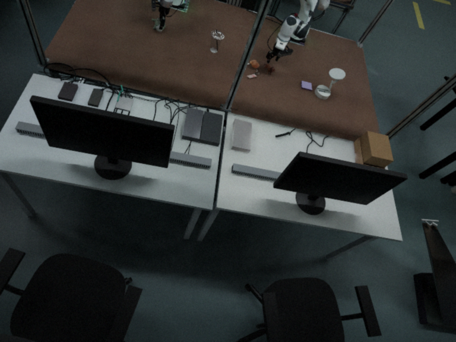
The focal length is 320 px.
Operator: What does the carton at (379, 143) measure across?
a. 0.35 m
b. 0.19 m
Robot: b
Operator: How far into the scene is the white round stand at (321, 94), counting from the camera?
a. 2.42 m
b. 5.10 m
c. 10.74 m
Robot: a
